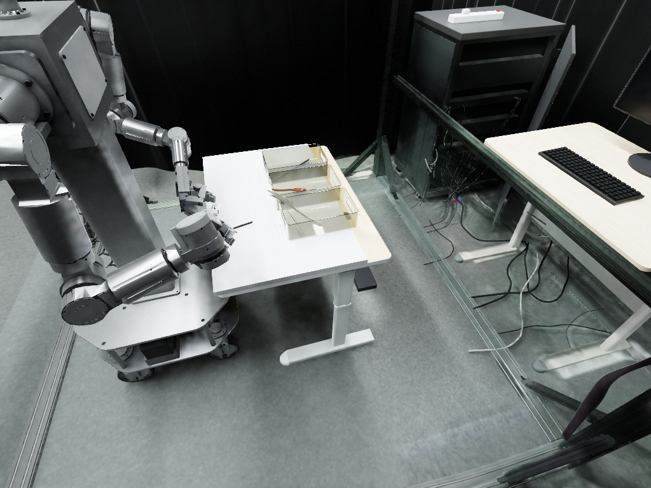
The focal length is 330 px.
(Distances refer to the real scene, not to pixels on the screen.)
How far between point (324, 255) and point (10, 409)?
1.450 meters

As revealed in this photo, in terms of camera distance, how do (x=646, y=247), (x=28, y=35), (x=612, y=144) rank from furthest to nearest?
1. (x=612, y=144)
2. (x=646, y=247)
3. (x=28, y=35)

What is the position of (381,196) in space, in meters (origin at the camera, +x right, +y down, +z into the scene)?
(0.412, -0.352, 2.443)

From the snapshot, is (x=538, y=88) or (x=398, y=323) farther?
(x=538, y=88)

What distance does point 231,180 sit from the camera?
4.649 ft

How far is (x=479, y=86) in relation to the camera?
1.836m

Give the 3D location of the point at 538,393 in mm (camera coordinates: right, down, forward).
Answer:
(863, 603, 1349)

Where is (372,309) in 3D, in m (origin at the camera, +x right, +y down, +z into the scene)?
(0.245, 0.338, 1.727)

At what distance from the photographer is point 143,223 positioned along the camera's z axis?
1.053m

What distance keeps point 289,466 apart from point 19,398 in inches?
46.10

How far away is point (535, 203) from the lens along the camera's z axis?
1175mm

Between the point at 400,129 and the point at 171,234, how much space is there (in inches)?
69.02

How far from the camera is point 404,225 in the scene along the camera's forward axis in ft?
7.230

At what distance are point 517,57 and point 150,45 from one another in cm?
214.1

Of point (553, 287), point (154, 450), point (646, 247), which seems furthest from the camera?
point (553, 287)

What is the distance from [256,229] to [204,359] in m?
0.725

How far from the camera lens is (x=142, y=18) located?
1.953m

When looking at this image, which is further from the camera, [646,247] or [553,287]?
[553,287]

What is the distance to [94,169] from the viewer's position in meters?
0.882

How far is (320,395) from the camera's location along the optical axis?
1.409 m

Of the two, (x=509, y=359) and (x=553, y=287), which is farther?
(x=553, y=287)

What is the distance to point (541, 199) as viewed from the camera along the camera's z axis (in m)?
1.149

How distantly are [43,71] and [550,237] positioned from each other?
2.044m
